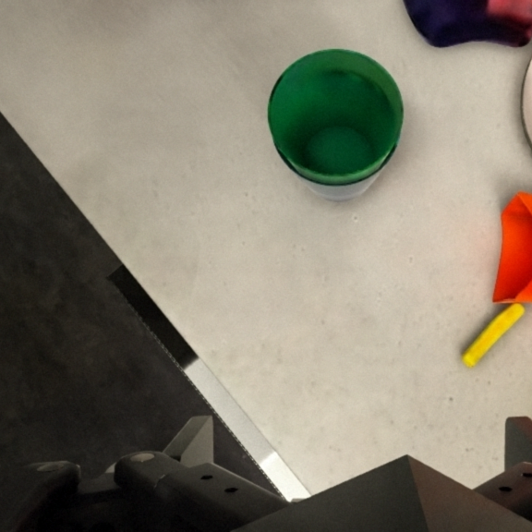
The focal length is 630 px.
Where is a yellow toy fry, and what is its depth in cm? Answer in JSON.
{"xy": [514, 311], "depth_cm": 43.3}
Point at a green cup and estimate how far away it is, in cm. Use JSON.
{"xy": [322, 101], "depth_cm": 42.0}
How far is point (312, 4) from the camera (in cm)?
48.8
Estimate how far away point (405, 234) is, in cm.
45.4
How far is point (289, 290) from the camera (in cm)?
44.7
